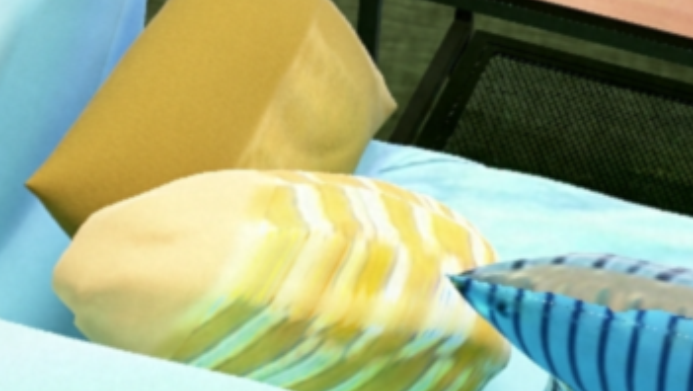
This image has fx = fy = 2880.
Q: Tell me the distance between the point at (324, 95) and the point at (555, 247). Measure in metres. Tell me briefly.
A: Just about 0.25m.
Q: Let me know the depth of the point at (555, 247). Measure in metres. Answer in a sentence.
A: It's 2.55m away.
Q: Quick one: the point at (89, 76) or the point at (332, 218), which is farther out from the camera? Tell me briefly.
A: Probably the point at (89, 76).
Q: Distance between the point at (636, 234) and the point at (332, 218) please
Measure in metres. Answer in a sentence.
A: I get 0.52m.
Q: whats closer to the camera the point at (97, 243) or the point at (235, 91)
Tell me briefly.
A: The point at (97, 243).
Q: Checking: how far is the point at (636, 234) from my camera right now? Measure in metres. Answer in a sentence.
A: It's 2.58m away.
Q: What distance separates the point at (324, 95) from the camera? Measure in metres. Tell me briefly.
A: About 2.50m from the camera.
